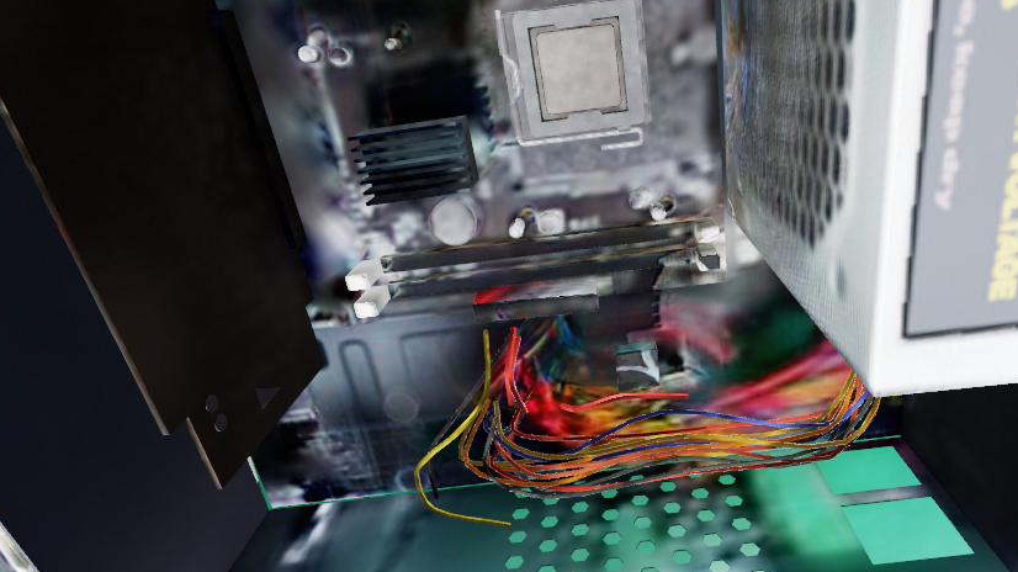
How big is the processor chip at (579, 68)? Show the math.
Real size: about 3.4 cm
Edges: (535, 75), (623, 63)
Apparent size = sqrt((623 - 535)^2 + (75 - 63)^2) = 89 px
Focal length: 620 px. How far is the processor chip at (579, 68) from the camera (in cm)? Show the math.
Depth = focal length * real size / apparent size = 620 * 3.4 / 89 = 23.7 cm
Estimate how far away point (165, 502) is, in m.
0.264
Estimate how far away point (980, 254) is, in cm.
12.4
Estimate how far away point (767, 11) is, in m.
0.184
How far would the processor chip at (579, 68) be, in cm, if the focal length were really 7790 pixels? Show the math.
Depth = focal length * real size / apparent size = 7790 * 3.4 / 89 = 297.6 cm
